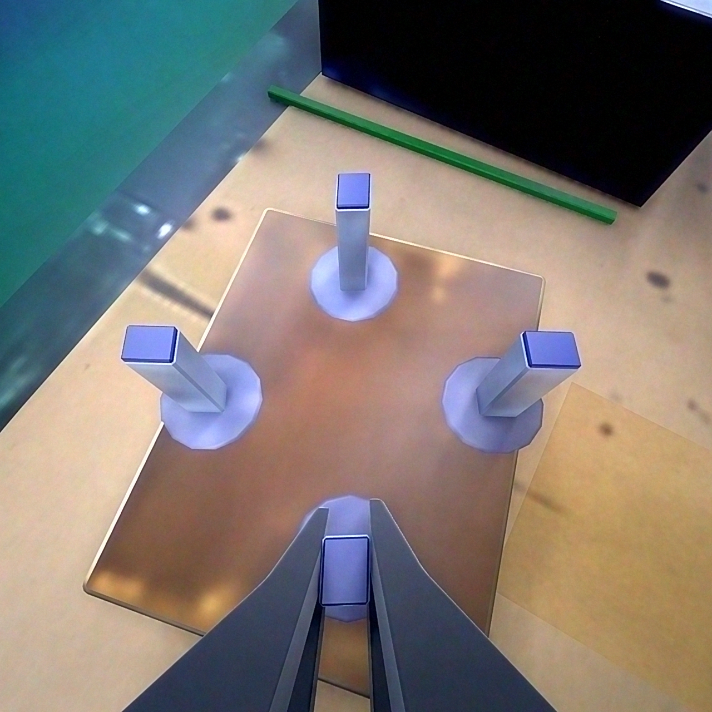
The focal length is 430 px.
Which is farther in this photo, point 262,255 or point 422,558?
point 262,255

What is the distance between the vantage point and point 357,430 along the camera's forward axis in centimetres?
13.9

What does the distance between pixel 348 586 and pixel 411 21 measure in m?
0.23

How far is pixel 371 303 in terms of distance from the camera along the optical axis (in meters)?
0.16

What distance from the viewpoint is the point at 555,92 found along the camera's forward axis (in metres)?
0.19

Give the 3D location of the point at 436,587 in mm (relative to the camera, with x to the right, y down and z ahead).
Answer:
(12, 35, 66)

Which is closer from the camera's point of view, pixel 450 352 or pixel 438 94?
pixel 450 352

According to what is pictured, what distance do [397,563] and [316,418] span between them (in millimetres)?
72

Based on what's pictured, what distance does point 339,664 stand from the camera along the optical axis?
0.12m

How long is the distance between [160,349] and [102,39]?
0.28 meters

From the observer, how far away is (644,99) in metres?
0.18

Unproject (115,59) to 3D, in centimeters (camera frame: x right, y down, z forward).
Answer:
(-14.3, -17.7, 25.9)

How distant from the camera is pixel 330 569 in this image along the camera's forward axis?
0.08 metres

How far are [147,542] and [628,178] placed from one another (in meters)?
0.25

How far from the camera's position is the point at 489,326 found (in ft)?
0.51

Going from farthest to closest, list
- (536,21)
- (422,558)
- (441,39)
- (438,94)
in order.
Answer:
(438,94) → (441,39) → (536,21) → (422,558)

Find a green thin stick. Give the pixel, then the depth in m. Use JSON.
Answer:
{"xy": [524, 184], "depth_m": 0.218}

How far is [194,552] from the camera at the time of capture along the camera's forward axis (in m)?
0.13
